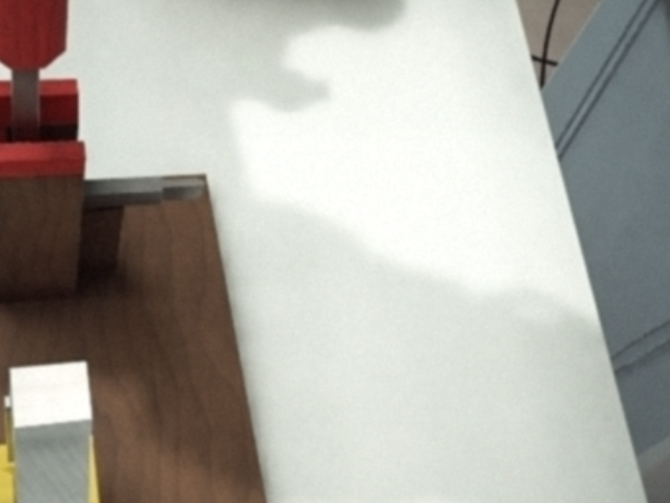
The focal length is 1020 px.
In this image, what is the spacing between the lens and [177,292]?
1.013ft

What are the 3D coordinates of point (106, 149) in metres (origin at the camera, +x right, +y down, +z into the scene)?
(-0.076, -0.034, 0.336)

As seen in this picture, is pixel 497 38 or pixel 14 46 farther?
pixel 497 38

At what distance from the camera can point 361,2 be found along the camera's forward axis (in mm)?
399

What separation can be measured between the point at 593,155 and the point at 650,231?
0.395 ft

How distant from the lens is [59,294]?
29.5cm

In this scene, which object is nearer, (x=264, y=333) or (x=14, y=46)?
(x=14, y=46)

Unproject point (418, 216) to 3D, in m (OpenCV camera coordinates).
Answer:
(0.029, -0.012, 0.354)

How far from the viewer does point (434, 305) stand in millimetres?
337

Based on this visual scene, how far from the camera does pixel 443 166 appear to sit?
0.367 meters

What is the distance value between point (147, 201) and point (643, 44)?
69.2 cm

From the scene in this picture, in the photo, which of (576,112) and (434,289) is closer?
(434,289)

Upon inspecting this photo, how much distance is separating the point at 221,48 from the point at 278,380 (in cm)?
13.0

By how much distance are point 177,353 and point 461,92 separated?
6.19 inches

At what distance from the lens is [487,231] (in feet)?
1.174

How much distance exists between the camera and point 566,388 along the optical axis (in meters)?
0.334

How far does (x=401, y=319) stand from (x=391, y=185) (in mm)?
52

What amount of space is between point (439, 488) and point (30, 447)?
170mm

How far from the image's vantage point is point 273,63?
37.2cm

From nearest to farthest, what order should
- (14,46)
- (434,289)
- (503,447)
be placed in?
(14,46) < (503,447) < (434,289)

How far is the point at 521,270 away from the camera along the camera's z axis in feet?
1.158

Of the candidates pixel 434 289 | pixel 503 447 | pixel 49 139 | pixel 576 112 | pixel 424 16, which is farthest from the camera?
pixel 576 112

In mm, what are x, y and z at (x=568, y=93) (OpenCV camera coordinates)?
(225, -153, 1002)
